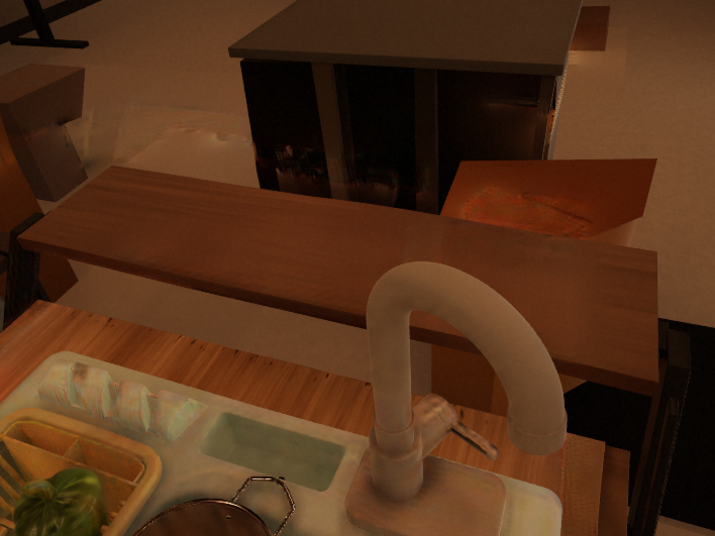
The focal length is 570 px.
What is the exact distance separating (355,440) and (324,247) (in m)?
0.212

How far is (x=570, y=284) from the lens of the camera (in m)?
0.467

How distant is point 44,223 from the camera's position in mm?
602

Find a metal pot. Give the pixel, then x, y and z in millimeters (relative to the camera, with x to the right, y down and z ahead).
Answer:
(187,526), at (-102, 155, 341)

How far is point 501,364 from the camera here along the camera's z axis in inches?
7.61

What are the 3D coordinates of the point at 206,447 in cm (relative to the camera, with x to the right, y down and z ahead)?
(-10.1, 12.0, 38.0)

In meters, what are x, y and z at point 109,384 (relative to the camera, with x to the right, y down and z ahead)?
(-0.175, 0.082, 0.402)

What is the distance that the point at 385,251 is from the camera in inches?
20.43

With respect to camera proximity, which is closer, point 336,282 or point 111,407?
point 111,407

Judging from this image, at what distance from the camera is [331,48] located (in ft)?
4.300

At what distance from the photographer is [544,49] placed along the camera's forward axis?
119.8 centimetres

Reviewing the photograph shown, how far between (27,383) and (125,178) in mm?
307

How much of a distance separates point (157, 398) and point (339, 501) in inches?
5.74

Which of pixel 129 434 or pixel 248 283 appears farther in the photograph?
pixel 248 283

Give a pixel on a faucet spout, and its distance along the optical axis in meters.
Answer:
[488, 330], 0.192 meters

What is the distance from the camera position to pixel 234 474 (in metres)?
0.353

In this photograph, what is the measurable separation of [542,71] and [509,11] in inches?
13.72

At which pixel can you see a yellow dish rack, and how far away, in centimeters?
[110, 459], 37.1 centimeters

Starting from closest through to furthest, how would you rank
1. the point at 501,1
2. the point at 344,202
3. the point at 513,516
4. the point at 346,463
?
the point at 513,516
the point at 346,463
the point at 344,202
the point at 501,1

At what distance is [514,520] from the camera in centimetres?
31.8
